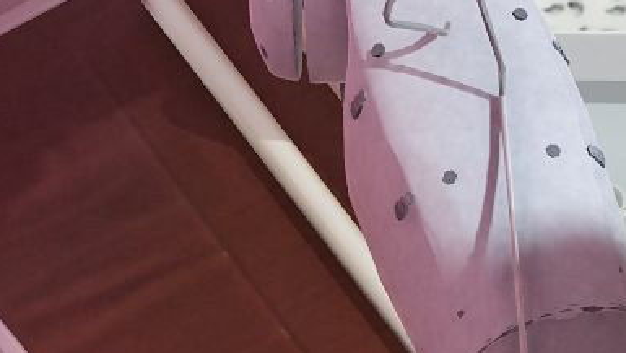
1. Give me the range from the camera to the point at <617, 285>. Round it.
Approx. 1.7 metres.
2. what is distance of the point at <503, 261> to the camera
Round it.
Approx. 1.7 metres.
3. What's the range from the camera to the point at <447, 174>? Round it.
Approx. 1.7 metres.
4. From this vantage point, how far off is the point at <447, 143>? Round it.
Approx. 1.7 metres.
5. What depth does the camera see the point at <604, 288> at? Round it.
Approx. 1.7 metres.
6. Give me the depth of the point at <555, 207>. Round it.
Approx. 1.7 metres.
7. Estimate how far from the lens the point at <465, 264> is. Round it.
Approx. 1.7 metres.
